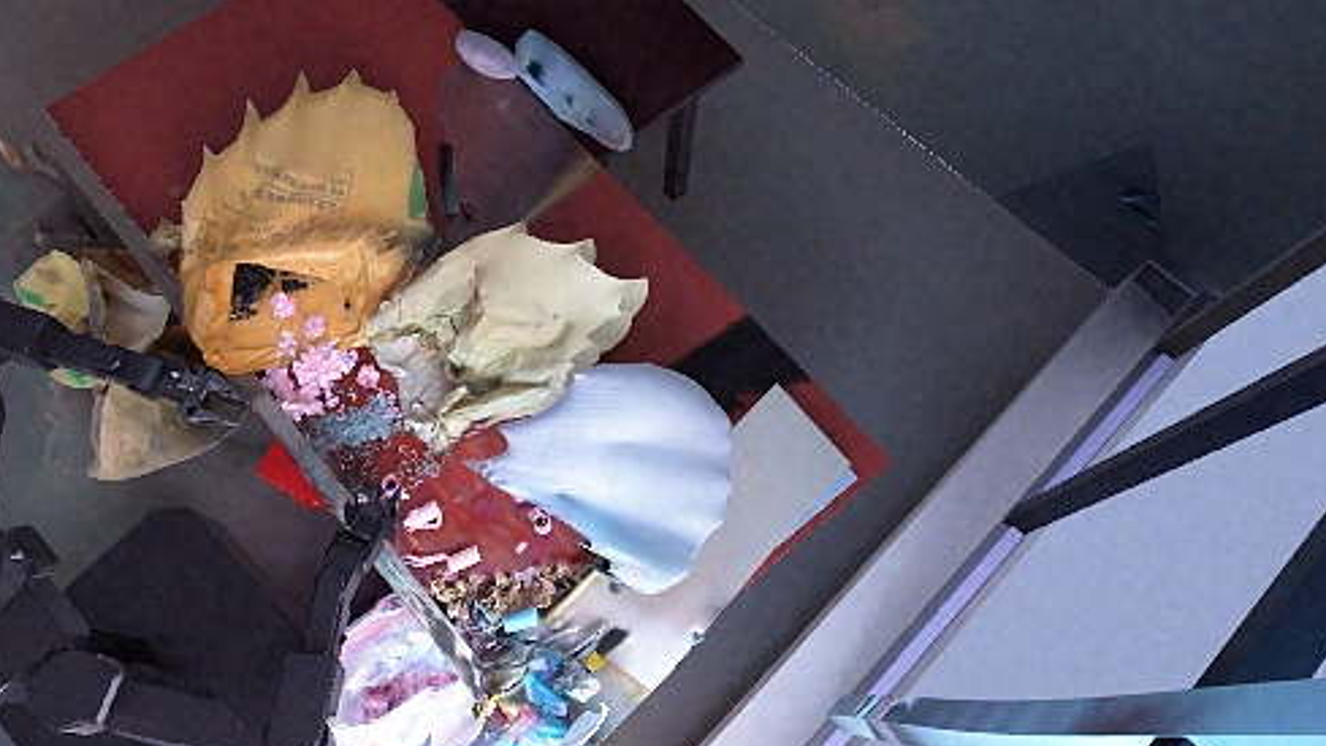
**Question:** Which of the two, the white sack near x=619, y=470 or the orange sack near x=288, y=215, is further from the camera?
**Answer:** orange sack

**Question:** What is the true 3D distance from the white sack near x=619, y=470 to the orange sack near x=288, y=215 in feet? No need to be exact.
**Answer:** 3

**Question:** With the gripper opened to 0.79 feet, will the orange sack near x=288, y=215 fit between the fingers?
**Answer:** No.

